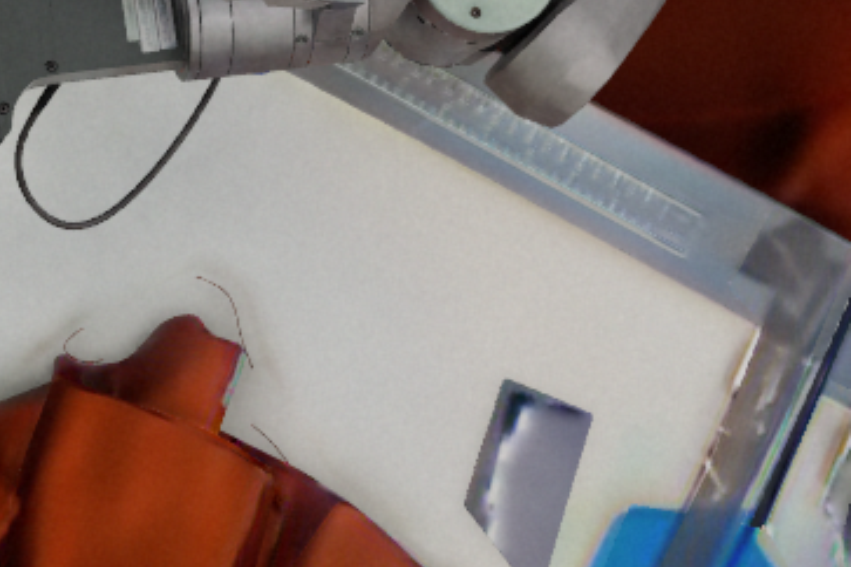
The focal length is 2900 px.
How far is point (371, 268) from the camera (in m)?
1.47
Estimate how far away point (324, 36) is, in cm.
114.8
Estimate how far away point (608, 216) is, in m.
1.50
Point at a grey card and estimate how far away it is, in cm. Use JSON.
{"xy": [538, 429], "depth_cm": 147.6}
